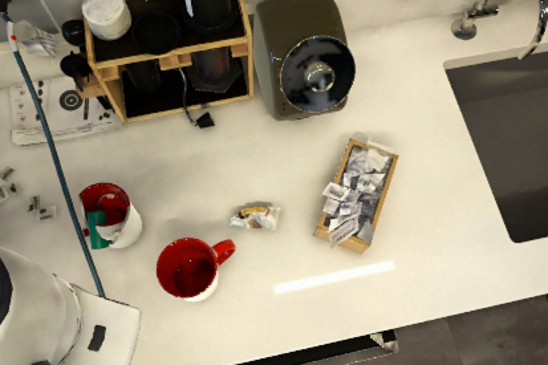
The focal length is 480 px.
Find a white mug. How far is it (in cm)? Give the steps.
Pixel: (190, 268)
Edge pixels: (194, 301), (197, 239)
Apparent span = sqrt((197 - 194)**2 + (301 - 239)**2) = 62 px
Real span ~ 9.5 cm
Distance from the camera = focal length * real span / apparent span = 480 * 9.5 / 62 = 73.5 cm
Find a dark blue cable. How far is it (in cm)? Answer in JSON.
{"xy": [98, 287], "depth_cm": 74.1}
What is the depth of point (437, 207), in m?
0.867
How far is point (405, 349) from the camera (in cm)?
160.5
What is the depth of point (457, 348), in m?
1.610
